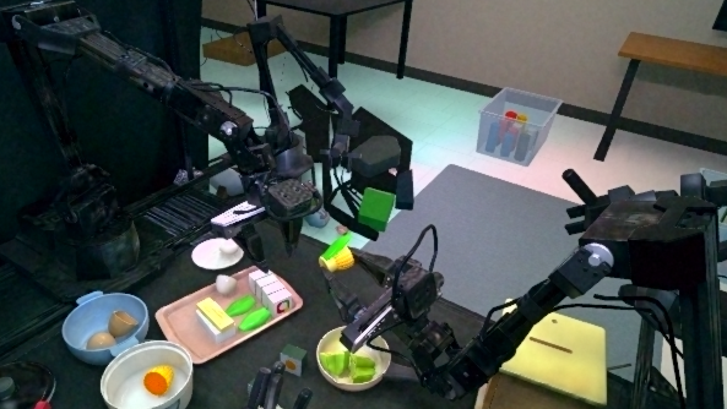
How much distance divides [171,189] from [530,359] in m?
0.870

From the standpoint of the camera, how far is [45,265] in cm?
87.2

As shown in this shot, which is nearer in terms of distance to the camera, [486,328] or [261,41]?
[486,328]

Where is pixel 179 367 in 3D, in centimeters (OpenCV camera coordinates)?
(-27.5, 24.5, 73.8)

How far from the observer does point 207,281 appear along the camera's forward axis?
0.929 m

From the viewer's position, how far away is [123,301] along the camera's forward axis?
812 millimetres

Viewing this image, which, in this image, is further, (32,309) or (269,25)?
(269,25)

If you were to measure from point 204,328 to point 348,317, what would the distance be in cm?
30.4

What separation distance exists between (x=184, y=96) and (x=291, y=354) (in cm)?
40.8

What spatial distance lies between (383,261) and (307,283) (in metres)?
0.300

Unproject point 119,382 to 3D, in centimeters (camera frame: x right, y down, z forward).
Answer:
(-34.9, 25.5, 70.5)

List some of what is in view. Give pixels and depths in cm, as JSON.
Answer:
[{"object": "blue pot", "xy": [79, 333], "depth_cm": 77.6}]

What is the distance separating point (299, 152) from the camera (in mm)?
1285

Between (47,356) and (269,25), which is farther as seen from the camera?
(269,25)

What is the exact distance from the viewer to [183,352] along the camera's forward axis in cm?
71.9

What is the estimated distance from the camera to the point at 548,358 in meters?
0.689

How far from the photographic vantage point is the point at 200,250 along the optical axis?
3.261 feet

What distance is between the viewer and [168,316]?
2.764 feet
